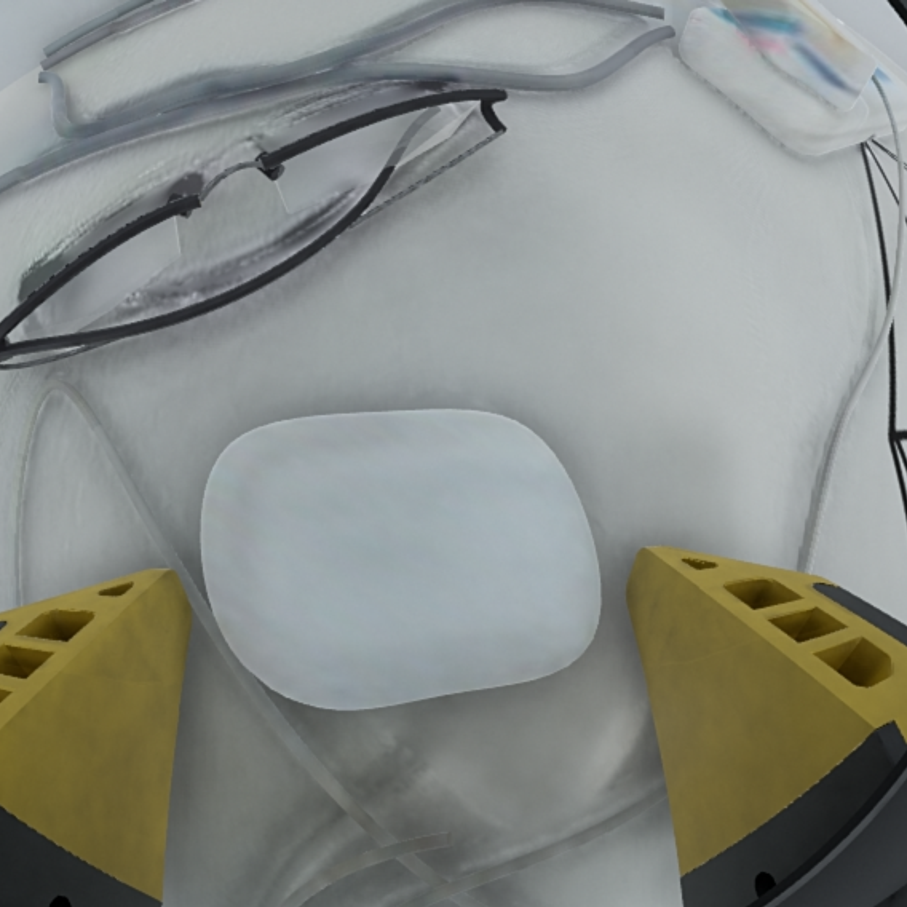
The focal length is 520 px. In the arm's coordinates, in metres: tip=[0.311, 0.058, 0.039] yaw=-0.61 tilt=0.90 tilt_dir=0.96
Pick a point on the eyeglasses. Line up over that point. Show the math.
Eyeglasses: pixel (323, 173)
Spot straight below the gripper: (408, 588)
Gap right in the image ≈ -0.017 m
Gap up in the image ≈ 0.101 m
Image right, in the arm's axes = (cos(yaw), sin(yaw)) = (cos(-0.61), sin(-0.61)) = (0.820, -0.573)
Image up, in the arm's axes = (-sin(yaw), cos(yaw)) = (0.573, 0.820)
Move = gap right × image right + gap up × image up = -0.017 × (0.820, -0.573) + 0.101 × (0.573, 0.820) = (0.044, 0.093) m
Goal = tip + move = (0.311, 0.058) + (0.044, 0.093) = (0.355, 0.151) m
Distance to move = √(0.044² + 0.093²) = 0.103 m
Lined up already (within 0.02 m)? 0.103 ≥ 0.02, so no
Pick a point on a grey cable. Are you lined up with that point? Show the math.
Grey cable: pixel (307, 82)
Spot straight below the gripper: (408, 588)
Gap right in the image ≈ -0.027 m
Gap up in the image ≈ 0.169 m
Image right, in the arm's axes = (cos(yaw), sin(yaw)) = (cos(-0.61), sin(-0.61)) = (0.820, -0.573)
Image up, in the arm's axes = (-sin(yaw), cos(yaw)) = (0.573, 0.820)
Move = gap right × image right + gap up × image up = -0.027 × (0.820, -0.573) + 0.169 × (0.573, 0.820) = (0.075, 0.154) m
Goal = tip + move = (0.311, 0.058) + (0.075, 0.154) = (0.386, 0.212) m
Distance to move = √(0.075² + 0.154²) = 0.171 m
Lined up (within 0.02 m)? 0.171 ≥ 0.02, so no
